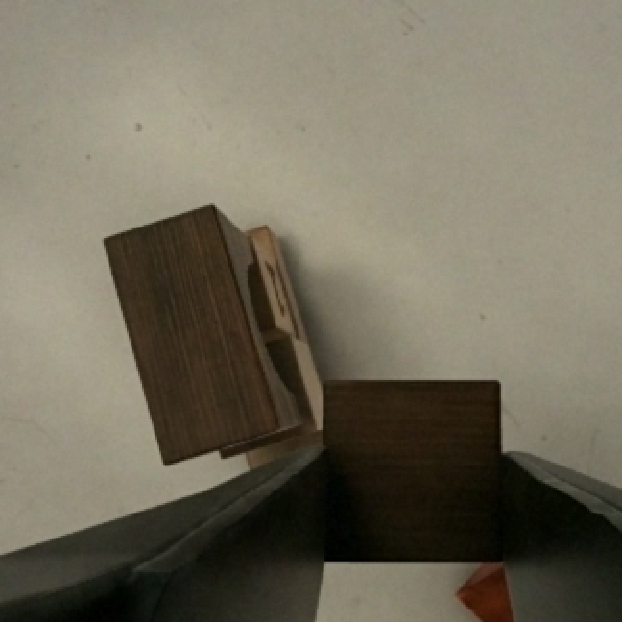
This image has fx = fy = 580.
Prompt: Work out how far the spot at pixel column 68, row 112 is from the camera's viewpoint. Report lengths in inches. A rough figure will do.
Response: 10 inches

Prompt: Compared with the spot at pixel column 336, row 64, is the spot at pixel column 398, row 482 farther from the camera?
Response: nope

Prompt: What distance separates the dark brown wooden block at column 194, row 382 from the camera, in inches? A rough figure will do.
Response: 6 inches

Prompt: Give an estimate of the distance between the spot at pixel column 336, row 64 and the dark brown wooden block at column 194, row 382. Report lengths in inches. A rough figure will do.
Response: 6 inches

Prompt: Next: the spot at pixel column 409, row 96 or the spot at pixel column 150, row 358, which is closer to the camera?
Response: the spot at pixel column 150, row 358

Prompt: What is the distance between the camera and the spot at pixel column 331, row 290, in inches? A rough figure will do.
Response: 9 inches

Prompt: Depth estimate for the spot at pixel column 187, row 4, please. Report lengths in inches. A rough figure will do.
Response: 10 inches

